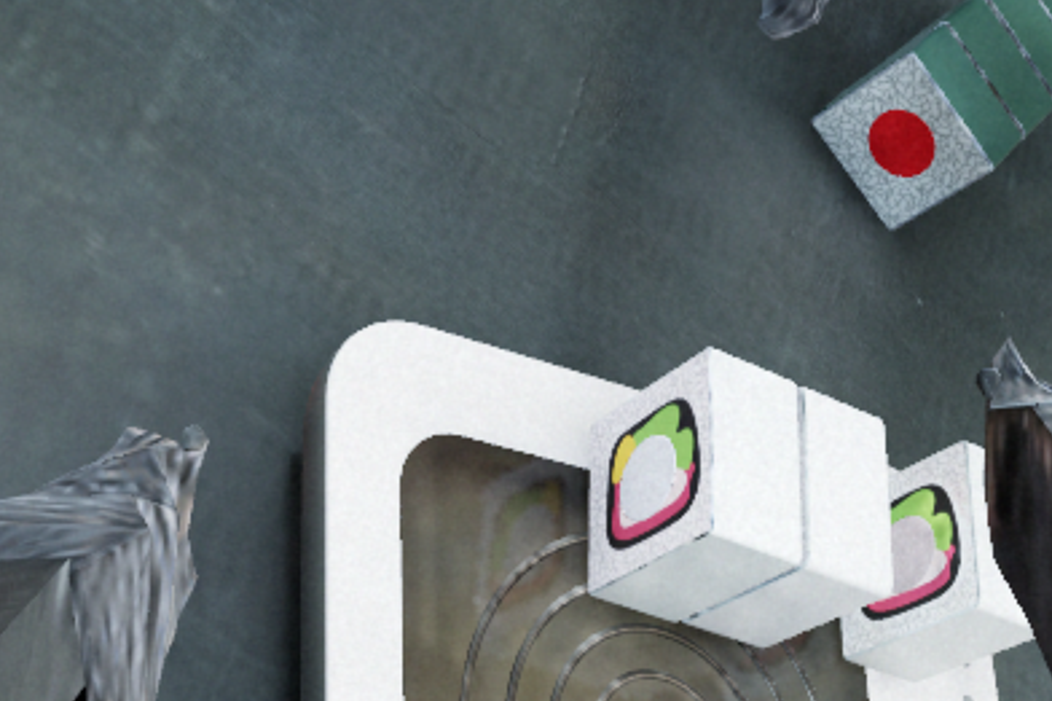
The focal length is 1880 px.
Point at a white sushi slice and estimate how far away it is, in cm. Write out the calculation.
Location: (860, 568)
Opposite edges: (765, 646), (879, 419)
Apparent span = √((879 - 765)² + (646 - 419)²) = 254 px
Real span ≈ 4.9 cm
Distance from the camera = focal length · real span / apparent span = 1880 · 4.9 / 254 = 36.3 cm
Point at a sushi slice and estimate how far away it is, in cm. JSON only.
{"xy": [1023, 103], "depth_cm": 49.0}
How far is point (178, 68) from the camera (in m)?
0.376
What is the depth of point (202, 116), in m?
0.376
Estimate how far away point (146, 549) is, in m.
0.126
